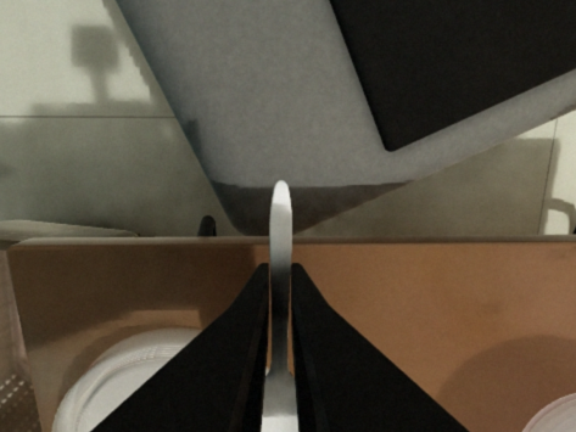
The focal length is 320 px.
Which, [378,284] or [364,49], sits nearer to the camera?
[378,284]

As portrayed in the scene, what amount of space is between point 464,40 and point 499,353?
0.20m

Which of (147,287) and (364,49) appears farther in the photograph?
(364,49)

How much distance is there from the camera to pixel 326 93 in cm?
22.9

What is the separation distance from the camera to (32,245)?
16.2cm

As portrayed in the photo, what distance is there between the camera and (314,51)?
8.79 inches

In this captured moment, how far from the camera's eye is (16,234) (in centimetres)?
28.6

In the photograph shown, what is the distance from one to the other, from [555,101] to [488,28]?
8.1cm

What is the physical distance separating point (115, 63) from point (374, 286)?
40.9 centimetres

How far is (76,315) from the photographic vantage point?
16.9cm

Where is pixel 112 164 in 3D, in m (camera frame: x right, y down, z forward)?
(-0.227, -0.066, 0.425)

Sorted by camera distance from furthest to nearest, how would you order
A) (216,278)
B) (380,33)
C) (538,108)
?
(538,108), (380,33), (216,278)

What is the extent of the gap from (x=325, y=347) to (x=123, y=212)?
0.44 m

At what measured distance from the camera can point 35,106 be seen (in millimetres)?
407

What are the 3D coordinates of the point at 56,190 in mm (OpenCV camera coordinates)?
(-303, -33, 430)

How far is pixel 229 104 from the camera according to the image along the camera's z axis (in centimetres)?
22.9

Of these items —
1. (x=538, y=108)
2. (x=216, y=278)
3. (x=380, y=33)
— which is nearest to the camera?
(x=216, y=278)

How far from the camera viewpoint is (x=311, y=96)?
230 mm

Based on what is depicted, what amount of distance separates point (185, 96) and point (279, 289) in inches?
6.95

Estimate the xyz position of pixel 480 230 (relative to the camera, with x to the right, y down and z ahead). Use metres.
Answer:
(0.276, 0.021, 0.457)

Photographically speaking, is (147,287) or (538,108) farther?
(538,108)

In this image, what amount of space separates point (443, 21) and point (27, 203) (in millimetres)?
511

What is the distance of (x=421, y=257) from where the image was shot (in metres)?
0.17
